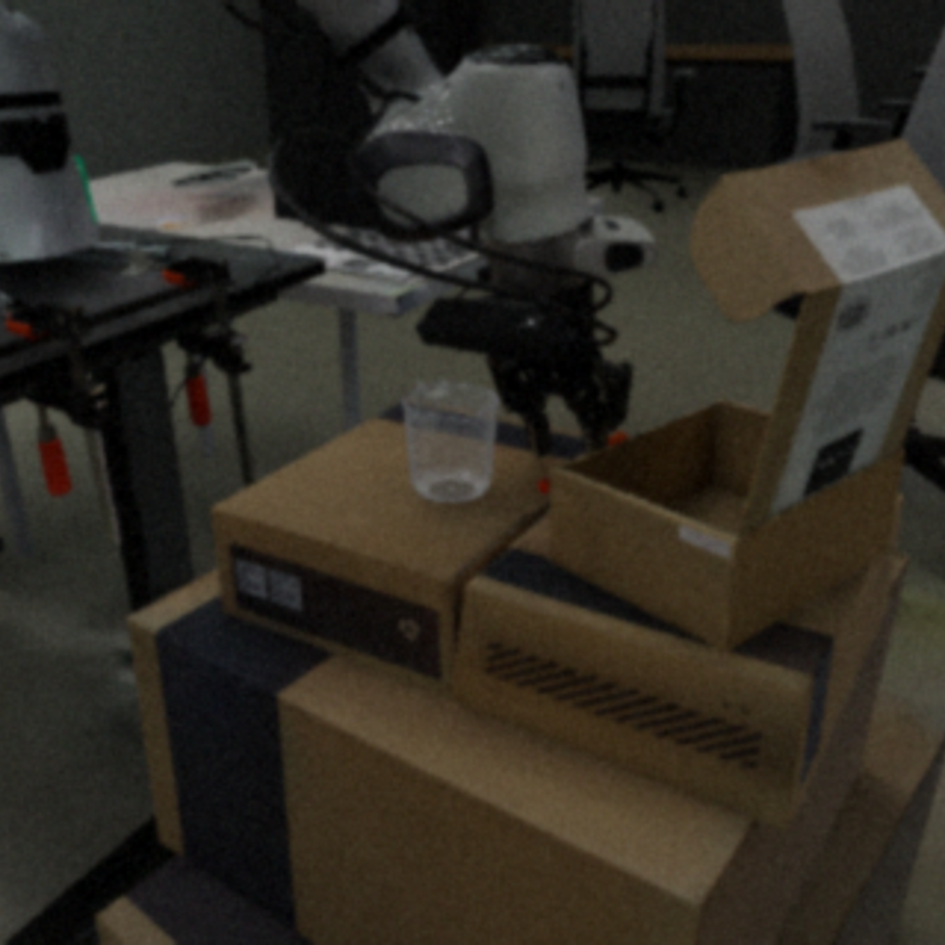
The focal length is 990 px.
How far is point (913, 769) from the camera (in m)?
1.06
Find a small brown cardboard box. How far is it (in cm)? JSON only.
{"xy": [733, 500], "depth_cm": 82.6}
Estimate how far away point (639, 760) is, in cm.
69.0
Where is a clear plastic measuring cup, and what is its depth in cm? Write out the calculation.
Pixel: (462, 450)
Opposite edges: (408, 437), (492, 444)
Span in the image = √((492 - 408)² + (444 - 437)²) = 84 px
Physical span ≈ 7.1 cm
Distance from the camera = focal length × physical span / span in the image = 990 × 7.1 / 84 = 83.7 cm
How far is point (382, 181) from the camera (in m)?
0.74
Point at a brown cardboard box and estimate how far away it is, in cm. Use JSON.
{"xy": [530, 618], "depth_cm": 70.0}
